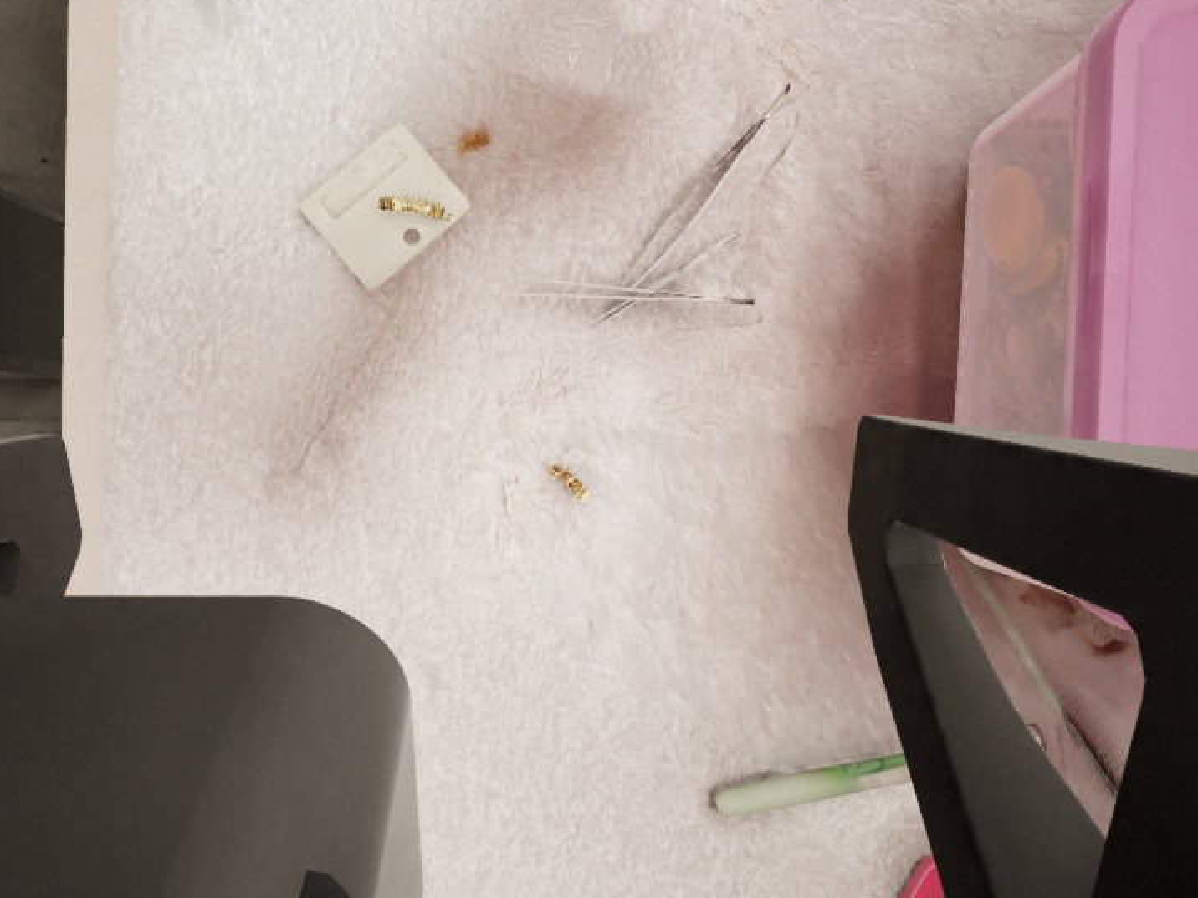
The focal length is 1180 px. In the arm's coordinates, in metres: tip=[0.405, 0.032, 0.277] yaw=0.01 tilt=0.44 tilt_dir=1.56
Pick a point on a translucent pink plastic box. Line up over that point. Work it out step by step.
Translucent pink plastic box: pixel (1018, 211)
Spot straight below the gripper: (516, 445)
Error right in the image ≈ 0.160 m
Error up in the image ≈ 0.075 m
Image right, in the arm's axes = (cos(yaw), sin(yaw)) = (cos(0.01), sin(0.01)) = (1.000, 0.010)
Image up, in the arm's axes = (-sin(yaw), cos(yaw)) = (-0.010, 1.000)
Move = error right × image right + error up × image up = 0.160 × (1.000, 0.010) + 0.075 × (-0.010, 1.000) = (0.159, 0.077) m
New position = tip + move = (0.405, 0.032) + (0.159, 0.077) = (0.564, 0.109) m
Distance to move = √(0.159² + 0.077²) = 0.177 m
Lined up before moving (within 0.02 m)? 0.177 ≥ 0.02, so no
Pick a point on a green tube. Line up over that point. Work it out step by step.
Green tube: pixel (854, 781)
Spot straight below the gripper: (516, 445)
Error right in the image ≈ 0.119 m
Error up in the image ≈ -0.117 m
Image right, in the arm's axes = (cos(yaw), sin(yaw)) = (cos(0.01), sin(0.01)) = (1.000, 0.010)
Image up, in the arm's axes = (-sin(yaw), cos(yaw)) = (-0.010, 1.000)
Move = error right × image right + error up × image up = 0.119 × (1.000, 0.010) + (-0.117) × (-0.010, 1.000) = (0.120, -0.116) m
New position = tip + move = (0.405, 0.032) + (0.120, -0.116) = (0.525, -0.084) m
Distance to move = √(0.120² + (-0.116)²) = 0.167 m
Lined up before moving (within 0.02 m)? 0.167 ≥ 0.02, so no
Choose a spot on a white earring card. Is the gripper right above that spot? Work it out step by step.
White earring card: pixel (348, 201)
Spot straight below the gripper: (516, 445)
Error right in the image ≈ -0.060 m
Error up in the image ≈ 0.088 m
Image right, in the arm's axes = (cos(yaw), sin(yaw)) = (cos(0.01), sin(0.01)) = (1.000, 0.010)
Image up, in the arm's axes = (-sin(yaw), cos(yaw)) = (-0.010, 1.000)
Move = error right × image right + error up × image up = -0.060 × (1.000, 0.010) + 0.088 × (-0.010, 1.000) = (-0.061, 0.087) m
New position = tip + move = (0.405, 0.032) + (-0.061, 0.087) = (0.344, 0.119) m
Distance to move = √((-0.061)² + 0.087²) = 0.106 m
Lined up (within 0.02 m)? 0.106 ≥ 0.02, so no
